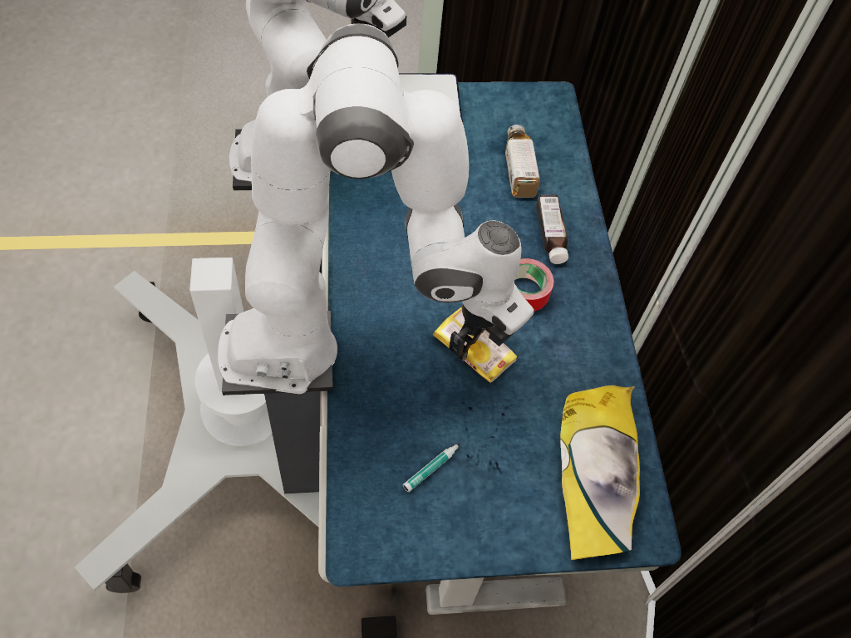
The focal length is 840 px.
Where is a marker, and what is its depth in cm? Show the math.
Location: (434, 463)
Edge pixels: (404, 489), (459, 443)
Size in the image = sqrt((459 - 404)^2 + (489 - 443)^2) = 72 px
Physical size: about 13.2 cm
Distance from the camera = focal length * physical size / size in the image = 840 * 13.2 / 72 = 154.0 cm
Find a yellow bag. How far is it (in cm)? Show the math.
Location: (598, 455)
Edge pixels: (595, 388), (605, 554)
Size in the image = sqrt((605 - 595)^2 + (554 - 388)^2) = 166 px
Physical size: about 29.8 cm
Distance from the camera = focal length * physical size / size in the image = 840 * 29.8 / 166 = 150.8 cm
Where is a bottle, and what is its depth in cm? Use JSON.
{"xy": [527, 180], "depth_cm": 182.7}
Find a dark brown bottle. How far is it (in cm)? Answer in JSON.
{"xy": [552, 222], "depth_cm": 178.2}
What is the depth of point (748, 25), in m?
1.510
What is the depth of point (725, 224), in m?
1.511
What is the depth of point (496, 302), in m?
1.438
